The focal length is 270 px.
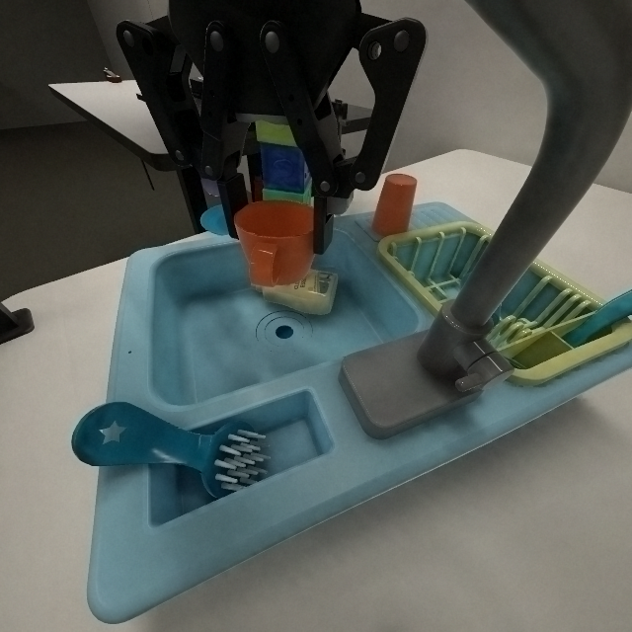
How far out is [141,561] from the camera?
0.11m

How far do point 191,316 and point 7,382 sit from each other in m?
0.19

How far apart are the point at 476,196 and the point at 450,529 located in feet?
2.20

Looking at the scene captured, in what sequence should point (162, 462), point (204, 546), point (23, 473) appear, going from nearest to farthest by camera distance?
point (204, 546) < point (162, 462) < point (23, 473)

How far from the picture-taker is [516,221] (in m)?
0.10

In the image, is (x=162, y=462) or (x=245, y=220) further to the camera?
(x=245, y=220)

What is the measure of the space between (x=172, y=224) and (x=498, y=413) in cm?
202.4

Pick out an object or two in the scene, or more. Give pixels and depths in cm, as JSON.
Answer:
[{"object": "orange cup", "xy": [383, 221], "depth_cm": 28.3}, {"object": "blue toy brush", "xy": [220, 468], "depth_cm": 14.5}, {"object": "orange container", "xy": [277, 224], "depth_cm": 20.8}]

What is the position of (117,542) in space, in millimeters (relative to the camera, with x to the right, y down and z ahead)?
(-86, 97, 116)

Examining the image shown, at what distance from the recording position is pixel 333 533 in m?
0.20

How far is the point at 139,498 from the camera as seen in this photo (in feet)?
0.42

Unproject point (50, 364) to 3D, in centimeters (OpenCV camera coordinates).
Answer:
(-27.8, 5.1, 28.3)

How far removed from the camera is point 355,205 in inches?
22.42

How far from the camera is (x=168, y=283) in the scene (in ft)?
0.88

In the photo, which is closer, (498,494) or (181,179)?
(498,494)

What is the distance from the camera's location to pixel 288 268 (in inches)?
6.96

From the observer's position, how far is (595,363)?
19.0 centimetres

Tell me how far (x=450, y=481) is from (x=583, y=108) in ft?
0.81
